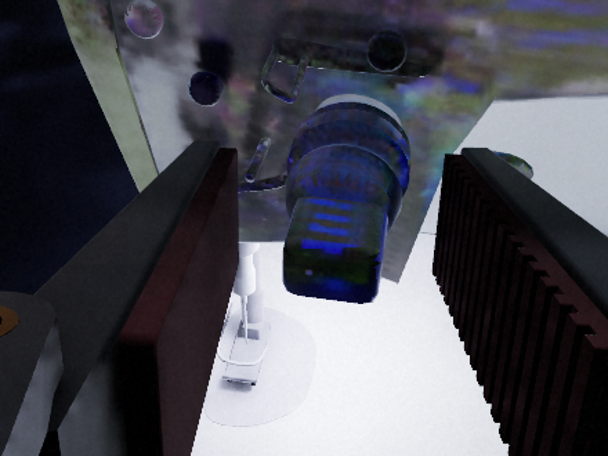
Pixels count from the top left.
<question>What 3D move, in the hand's own frame, puts the fingertips on the point at column 384, row 8?</question>
<answer>Shift 0.8 centimetres to the right, 3.2 centimetres up and 1.8 centimetres forward.</answer>
